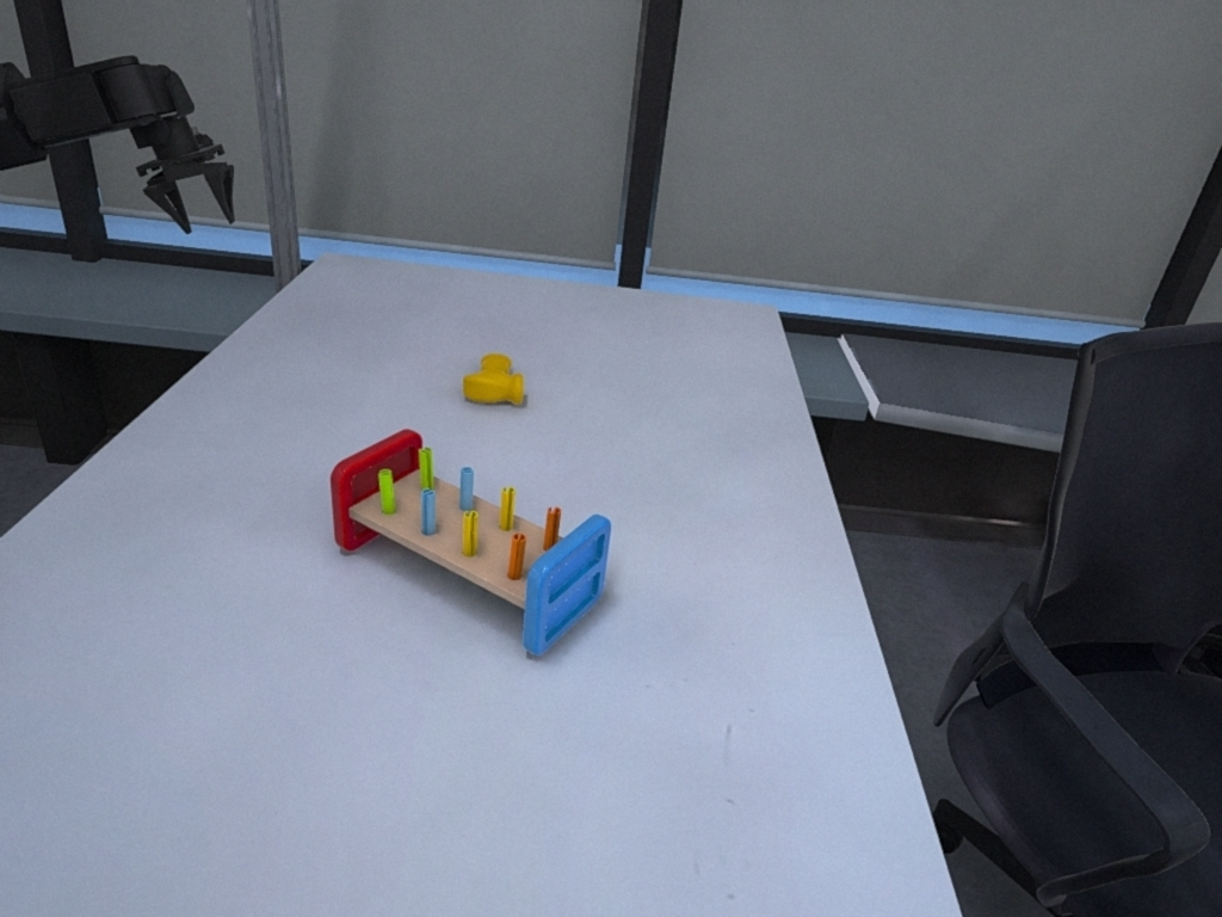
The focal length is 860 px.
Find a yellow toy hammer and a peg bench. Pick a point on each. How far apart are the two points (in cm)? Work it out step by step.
Yellow toy hammer: at (488, 381), depth ≈ 106.7 cm
Peg bench: at (524, 577), depth ≈ 72.1 cm
Offset across the image ≈ 21.1 cm
Depth offset = 106.7 - 72.1 = 34.6 cm
Straight-line distance = √(offset across the image² + depth offset²) = √(21.1² + 34.6²) = 40.5 cm
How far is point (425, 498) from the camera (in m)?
0.740
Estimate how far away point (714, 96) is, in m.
2.008
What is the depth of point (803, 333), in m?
2.286
